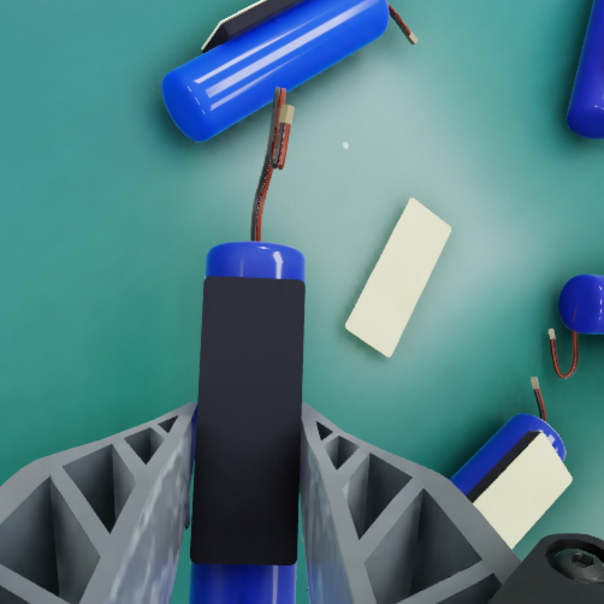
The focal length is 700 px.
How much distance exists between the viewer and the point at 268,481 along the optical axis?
10.7cm

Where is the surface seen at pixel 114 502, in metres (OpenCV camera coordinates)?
(-0.026, 0.028, 0.097)

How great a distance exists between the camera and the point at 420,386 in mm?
192

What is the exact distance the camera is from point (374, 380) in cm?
18.6

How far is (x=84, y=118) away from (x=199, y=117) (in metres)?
0.03

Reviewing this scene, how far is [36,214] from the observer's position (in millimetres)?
157

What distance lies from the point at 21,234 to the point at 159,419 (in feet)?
0.23

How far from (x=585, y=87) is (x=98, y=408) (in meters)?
0.17

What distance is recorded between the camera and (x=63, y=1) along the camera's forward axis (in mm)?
166

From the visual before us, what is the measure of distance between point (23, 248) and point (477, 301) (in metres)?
0.12

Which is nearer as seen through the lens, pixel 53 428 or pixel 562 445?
pixel 53 428

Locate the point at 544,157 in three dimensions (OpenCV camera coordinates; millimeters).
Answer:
(77, -46, 222)

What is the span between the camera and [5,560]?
2.88 inches

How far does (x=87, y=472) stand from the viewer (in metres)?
0.09

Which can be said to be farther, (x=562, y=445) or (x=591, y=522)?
(x=591, y=522)

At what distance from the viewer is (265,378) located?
0.358 feet

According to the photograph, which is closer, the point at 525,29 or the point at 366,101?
the point at 366,101
